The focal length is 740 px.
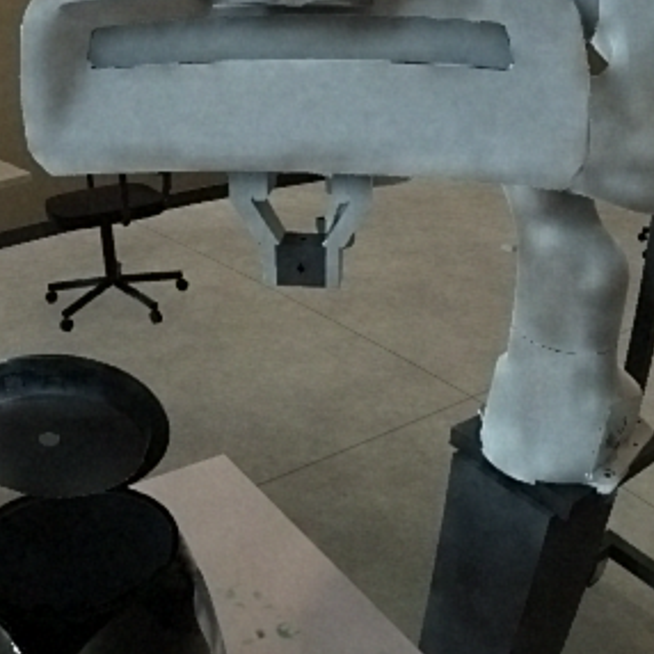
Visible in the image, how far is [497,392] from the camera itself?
2.488 feet

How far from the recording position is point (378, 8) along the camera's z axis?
0.22 meters

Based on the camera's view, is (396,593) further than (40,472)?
Yes

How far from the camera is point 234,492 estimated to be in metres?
0.71

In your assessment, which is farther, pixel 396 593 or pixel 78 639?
pixel 396 593

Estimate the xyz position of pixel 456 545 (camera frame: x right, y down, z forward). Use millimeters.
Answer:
(154, 246, 816)

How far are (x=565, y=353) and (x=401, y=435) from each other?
5.063 ft

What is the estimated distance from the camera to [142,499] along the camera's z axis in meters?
0.38

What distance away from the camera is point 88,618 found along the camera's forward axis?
11.64 inches

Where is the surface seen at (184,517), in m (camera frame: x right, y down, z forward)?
(-0.134, 0.181, 0.670)

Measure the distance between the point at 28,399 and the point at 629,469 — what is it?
2.123 feet

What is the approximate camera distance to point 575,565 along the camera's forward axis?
0.79 metres

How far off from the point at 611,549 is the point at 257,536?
3.923 feet

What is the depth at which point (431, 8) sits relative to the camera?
223 millimetres

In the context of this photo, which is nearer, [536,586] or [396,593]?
[536,586]

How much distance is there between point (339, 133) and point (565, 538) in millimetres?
622

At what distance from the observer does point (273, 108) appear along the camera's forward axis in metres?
0.24
